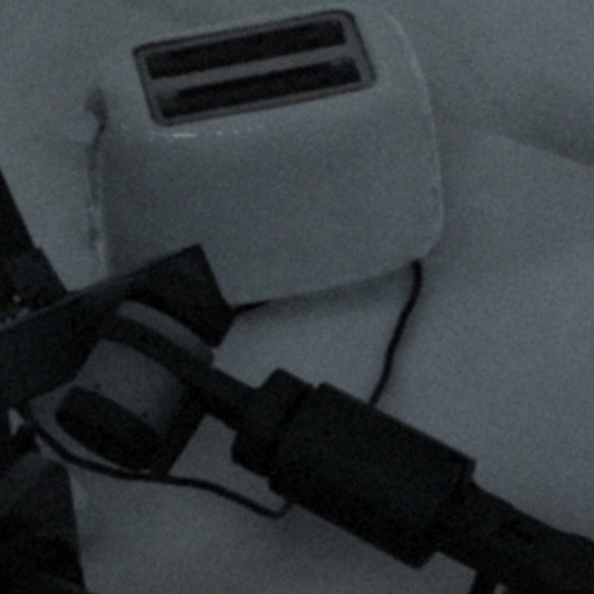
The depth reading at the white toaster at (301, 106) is 2.5 meters.
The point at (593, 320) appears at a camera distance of 2.6 meters.
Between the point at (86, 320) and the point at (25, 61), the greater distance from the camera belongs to the point at (25, 61).
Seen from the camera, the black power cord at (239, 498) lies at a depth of 2.4 meters.
